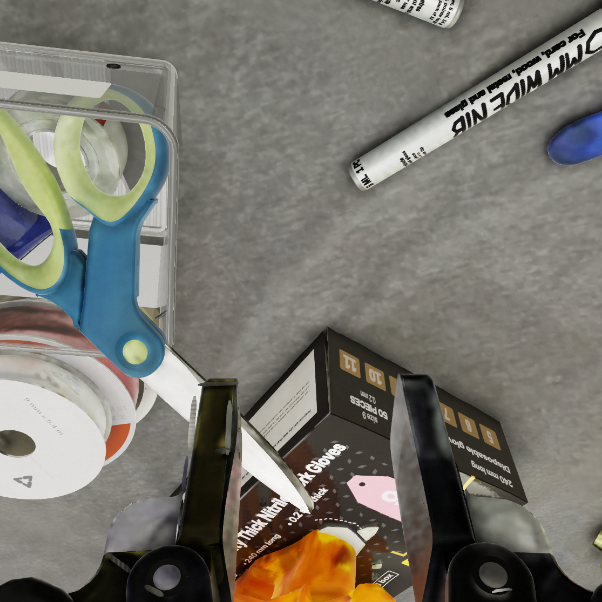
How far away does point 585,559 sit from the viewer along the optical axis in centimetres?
49.8

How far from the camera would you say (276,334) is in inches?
14.06

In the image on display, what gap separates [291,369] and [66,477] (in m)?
0.13

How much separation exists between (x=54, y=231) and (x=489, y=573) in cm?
19.6

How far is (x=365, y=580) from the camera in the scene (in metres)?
0.40

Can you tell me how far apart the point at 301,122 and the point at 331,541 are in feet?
0.72

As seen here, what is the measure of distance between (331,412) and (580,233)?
0.480ft

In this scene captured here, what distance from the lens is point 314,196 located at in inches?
12.16

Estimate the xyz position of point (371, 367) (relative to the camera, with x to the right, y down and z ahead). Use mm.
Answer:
(37, 35, 357)

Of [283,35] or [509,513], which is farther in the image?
[283,35]

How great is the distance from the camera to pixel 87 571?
488mm

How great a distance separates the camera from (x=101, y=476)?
1.400 feet

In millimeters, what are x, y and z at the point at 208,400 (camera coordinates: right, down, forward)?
(-18, 19, 129)

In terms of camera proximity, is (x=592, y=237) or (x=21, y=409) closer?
(x=21, y=409)

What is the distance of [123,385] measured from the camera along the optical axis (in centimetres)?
31.4

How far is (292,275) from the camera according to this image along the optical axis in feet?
1.09
